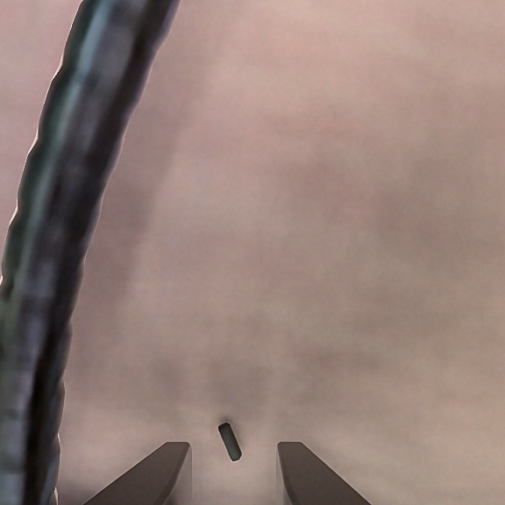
the spot at pixel (467,231) offset from fingertips ... Right: 4.2 centimeters; up: 3.9 centimeters; forward: 0.9 centimeters.
the spot at pixel (356,93) horizontal side vs hand ... Right.
Up/down to aim the gripper at the spot at pixel (356,93) (camera frame) ... Up.
